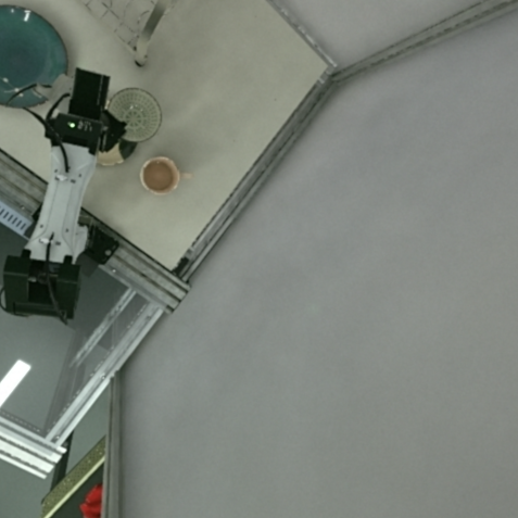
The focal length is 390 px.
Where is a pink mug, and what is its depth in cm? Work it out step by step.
Location: (161, 181)
Edges: (155, 194), (173, 162)
Size in the image = sqrt((173 - 155)^2 + (194 - 162)^2) = 37 px
True size ≈ 9.1 cm
Depth = focal length * true size / size in the image = 390 * 9.1 / 37 = 95.9 cm
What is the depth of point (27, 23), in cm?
85.1
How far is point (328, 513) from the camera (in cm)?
34.1
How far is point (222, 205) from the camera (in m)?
1.059
